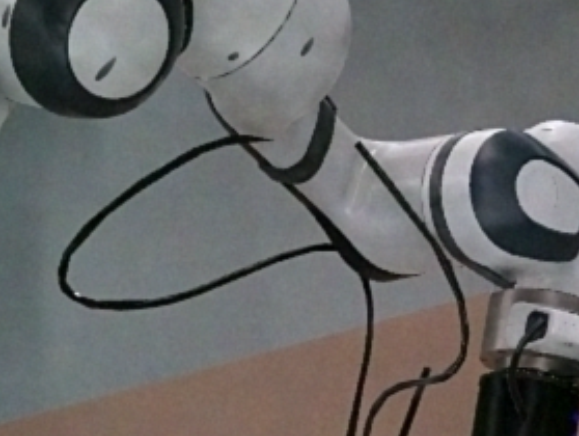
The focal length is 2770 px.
Measured from the camera, point column 223, row 106 is 1.83 metres away.
The depth of point column 169, row 30 is 1.64 metres.
In camera coordinates, point column 430, row 349 has a depth of 2.39 metres.
Given point column 247, row 140 and point column 59, row 17, the farther one from the lens is point column 247, row 140.
The estimated depth of point column 501, row 248 from the camera is 1.90 metres.
The estimated depth of point column 474, row 204 from the camera is 1.89 metres.
